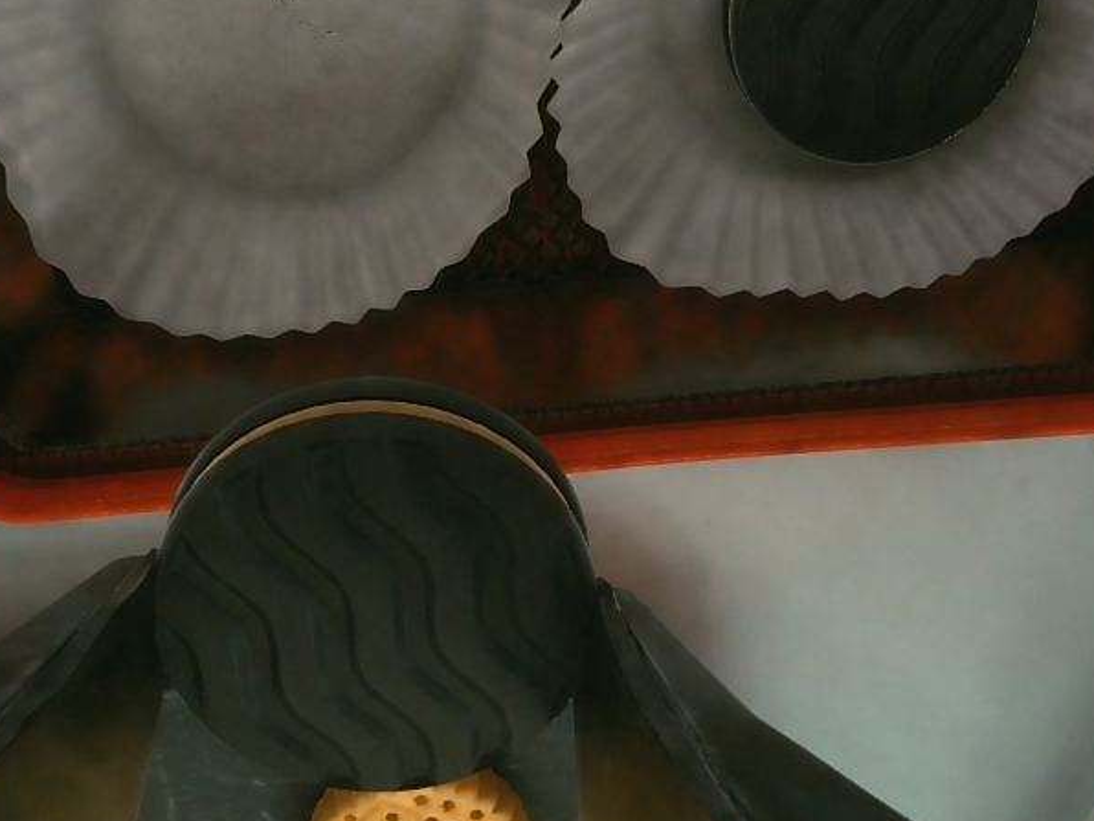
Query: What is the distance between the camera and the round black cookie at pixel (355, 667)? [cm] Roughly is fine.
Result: Approximately 14 cm
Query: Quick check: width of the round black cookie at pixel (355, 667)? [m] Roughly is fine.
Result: Approximately 0.04 m
